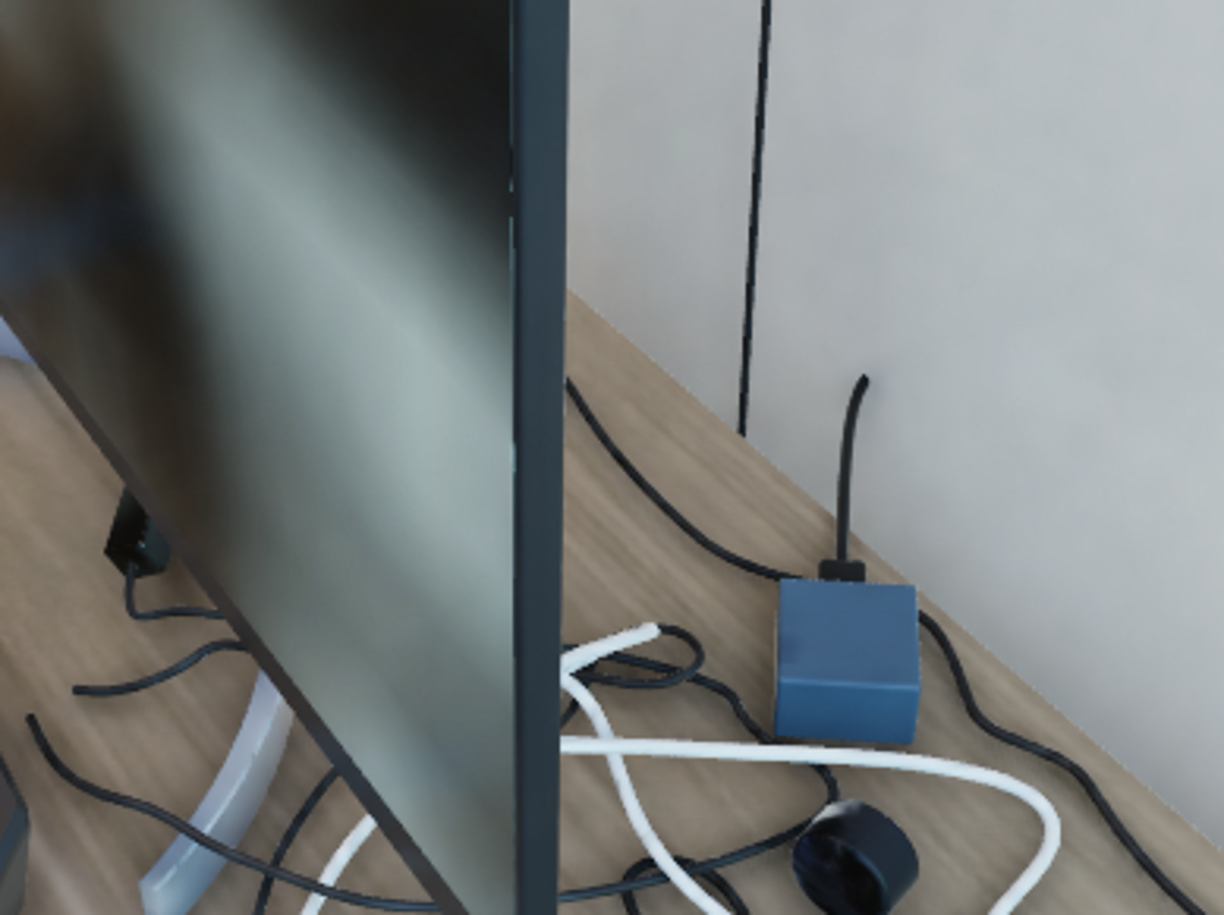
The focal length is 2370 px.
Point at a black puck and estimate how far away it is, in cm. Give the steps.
Position in the image: (851, 859)
Opposite edges: (813, 820), (898, 905)
Apparent size = √((898 - 813)² + (905 - 820)²) = 120 px
True size ≈ 3.8 cm
Distance from the camera = focal length × true size / apparent size = 2370 × 3.8 / 120 = 75.0 cm
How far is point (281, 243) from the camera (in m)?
0.610
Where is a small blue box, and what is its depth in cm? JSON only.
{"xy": [876, 671], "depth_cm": 83.4}
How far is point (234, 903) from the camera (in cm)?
80.5
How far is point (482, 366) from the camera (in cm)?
52.3
